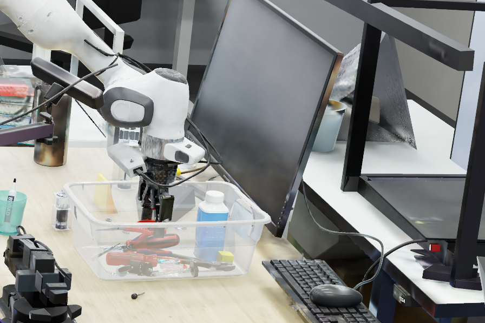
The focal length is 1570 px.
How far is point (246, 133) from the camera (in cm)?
368.2
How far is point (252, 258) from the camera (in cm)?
347.0
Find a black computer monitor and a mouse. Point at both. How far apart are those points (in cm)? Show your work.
Black computer monitor: pixel (259, 149), depth ≈ 359.6 cm
Mouse: pixel (334, 300), depth ≈ 307.0 cm
Gap in the image plane ≈ 34.0 cm
Depth gap = 359.6 - 307.0 = 52.6 cm
Total distance = sqrt(gap in the image plane^2 + depth gap^2) = sqrt(34.0^2 + 52.6^2) = 62.6 cm
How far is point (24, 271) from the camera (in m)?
2.92
